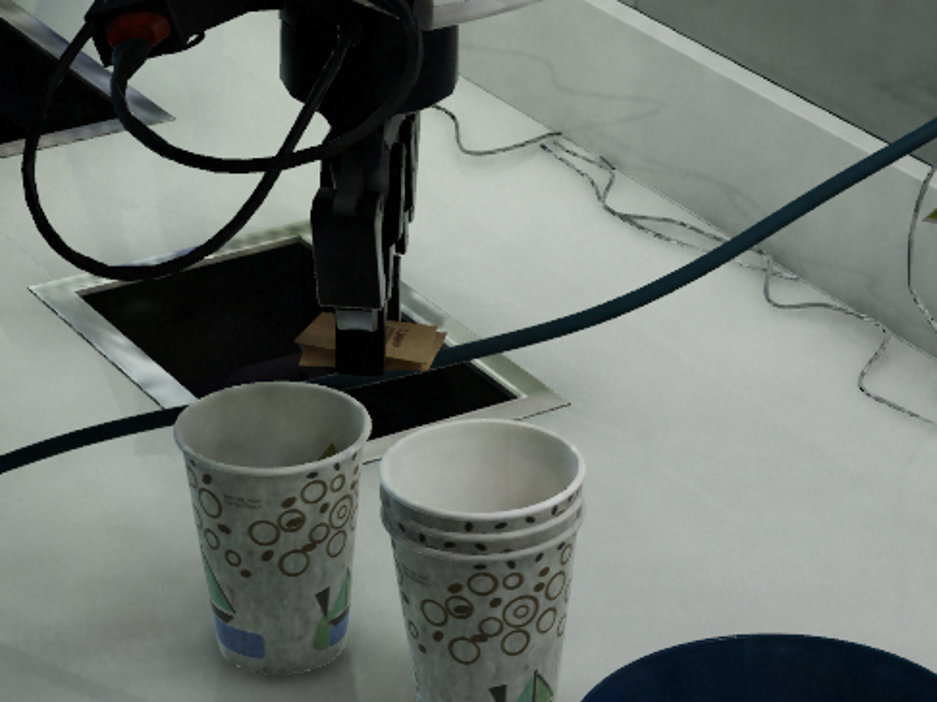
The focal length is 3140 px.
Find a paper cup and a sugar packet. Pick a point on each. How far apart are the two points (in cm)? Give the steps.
Paper cup: at (282, 594), depth ≈ 142.4 cm
Sugar packet: at (409, 348), depth ≈ 137.2 cm
Offset across the image ≈ 12.7 cm
Depth offset = 142.4 - 137.2 = 5.2 cm
Distance = sqrt(offset across the image^2 + depth offset^2) = sqrt(12.7^2 + 5.2^2) = 13.7 cm
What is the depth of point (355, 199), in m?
1.286
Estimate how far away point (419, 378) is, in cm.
179.8
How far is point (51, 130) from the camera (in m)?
2.199
